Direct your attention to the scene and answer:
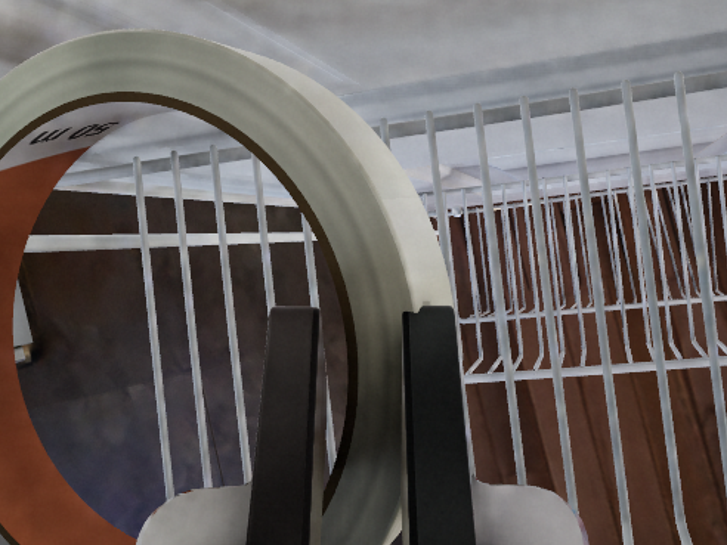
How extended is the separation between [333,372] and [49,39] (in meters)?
0.91

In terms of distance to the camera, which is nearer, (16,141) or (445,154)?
(16,141)

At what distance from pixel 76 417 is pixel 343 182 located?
112.4cm

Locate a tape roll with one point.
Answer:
(340, 194)

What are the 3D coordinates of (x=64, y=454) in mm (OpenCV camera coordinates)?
(-407, 247, 1154)

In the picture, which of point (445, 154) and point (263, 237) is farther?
point (445, 154)

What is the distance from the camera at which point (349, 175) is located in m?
0.11

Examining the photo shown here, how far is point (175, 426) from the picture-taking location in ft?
3.64

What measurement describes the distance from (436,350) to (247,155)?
0.508ft

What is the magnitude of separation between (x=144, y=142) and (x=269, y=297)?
2.45 inches

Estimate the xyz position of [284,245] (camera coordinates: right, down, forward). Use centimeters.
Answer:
(-10.0, -3.4, 106.3)

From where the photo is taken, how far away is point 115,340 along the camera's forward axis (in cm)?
112.9

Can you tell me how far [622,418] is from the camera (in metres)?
0.96

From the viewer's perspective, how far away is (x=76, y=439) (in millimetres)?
1149

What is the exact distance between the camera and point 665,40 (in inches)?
9.31

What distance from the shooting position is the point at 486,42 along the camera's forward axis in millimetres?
189

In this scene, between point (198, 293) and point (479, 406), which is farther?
point (198, 293)

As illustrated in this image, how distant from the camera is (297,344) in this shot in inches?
4.22
